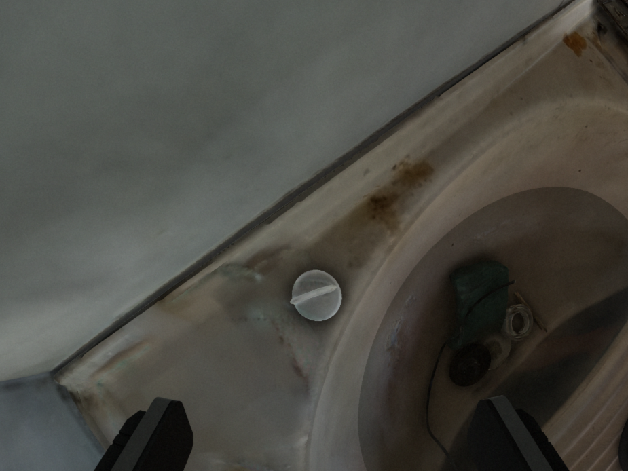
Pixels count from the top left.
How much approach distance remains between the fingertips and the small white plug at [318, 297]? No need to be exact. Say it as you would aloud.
Seven centimetres.
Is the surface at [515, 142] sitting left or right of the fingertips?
Right.
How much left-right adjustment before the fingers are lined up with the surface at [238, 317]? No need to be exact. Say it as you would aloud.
Left five centimetres.
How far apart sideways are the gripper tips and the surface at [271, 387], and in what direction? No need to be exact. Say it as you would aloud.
Left three centimetres.
